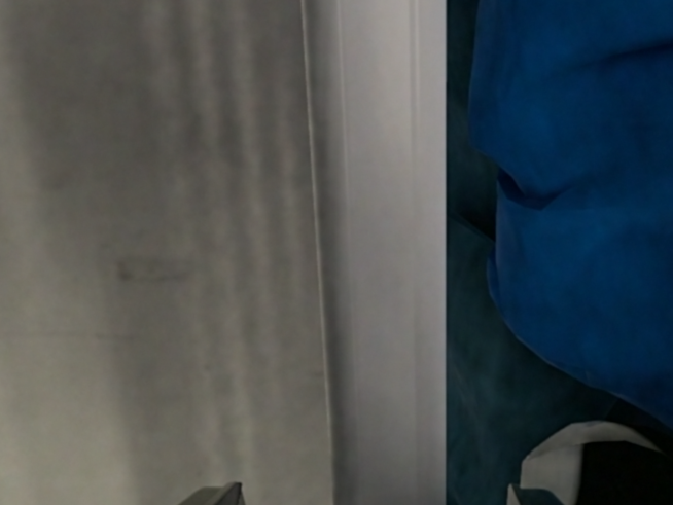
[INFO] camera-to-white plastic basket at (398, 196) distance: 10 cm.
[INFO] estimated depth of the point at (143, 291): 22 cm.
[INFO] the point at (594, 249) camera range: 13 cm.
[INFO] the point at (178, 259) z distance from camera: 22 cm.
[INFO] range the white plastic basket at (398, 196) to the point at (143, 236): 12 cm.
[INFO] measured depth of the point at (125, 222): 21 cm.
